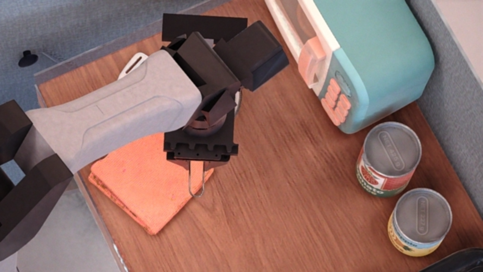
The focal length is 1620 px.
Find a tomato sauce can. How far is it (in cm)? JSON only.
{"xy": [387, 151], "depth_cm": 182.4}
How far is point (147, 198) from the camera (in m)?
1.86
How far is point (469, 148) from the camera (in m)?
1.84
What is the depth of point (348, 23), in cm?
178.7
